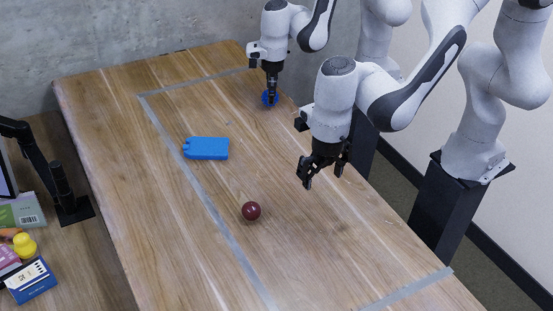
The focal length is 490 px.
est. distance the grey-green box at 20,206 to the blue ice pack at 213,152:
2 feet
nearest to cam (the blue white box at 29,276|the blue ice pack at 213,152):
the blue white box
